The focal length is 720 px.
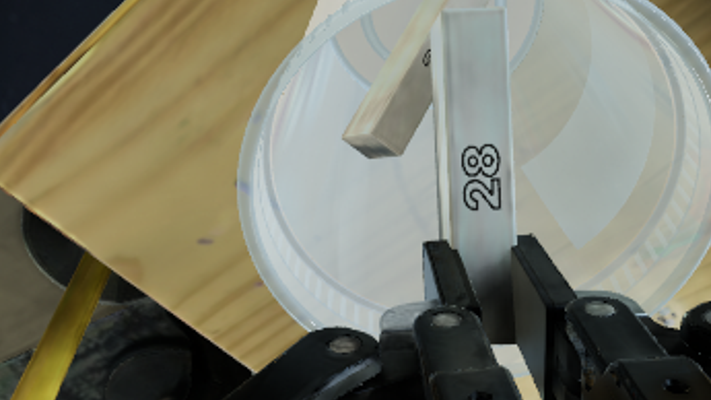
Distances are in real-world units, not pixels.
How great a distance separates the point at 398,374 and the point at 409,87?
135mm

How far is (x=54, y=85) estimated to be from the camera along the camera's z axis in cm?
29.9

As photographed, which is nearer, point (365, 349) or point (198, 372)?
point (365, 349)

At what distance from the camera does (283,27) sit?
0.933 feet

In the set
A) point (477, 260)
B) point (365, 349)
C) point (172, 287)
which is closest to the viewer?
point (365, 349)

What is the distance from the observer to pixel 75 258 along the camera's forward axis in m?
1.51

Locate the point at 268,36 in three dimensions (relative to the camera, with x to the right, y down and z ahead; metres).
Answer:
(-0.035, -0.066, 0.286)

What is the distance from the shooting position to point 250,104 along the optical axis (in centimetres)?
30.4

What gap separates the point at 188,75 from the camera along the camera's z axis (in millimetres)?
296

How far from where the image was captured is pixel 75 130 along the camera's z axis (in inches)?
12.24

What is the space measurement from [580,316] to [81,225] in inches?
10.80

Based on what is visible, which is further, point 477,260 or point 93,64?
point 93,64

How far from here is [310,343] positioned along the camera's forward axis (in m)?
0.12

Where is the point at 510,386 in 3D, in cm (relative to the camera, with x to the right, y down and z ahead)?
(2.1, 2.5, 9.6)

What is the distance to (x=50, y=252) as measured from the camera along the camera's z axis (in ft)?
4.94

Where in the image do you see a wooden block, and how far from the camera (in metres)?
[468,198], 0.159 metres

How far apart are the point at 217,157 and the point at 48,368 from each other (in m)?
1.05

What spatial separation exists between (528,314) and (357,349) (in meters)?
0.05
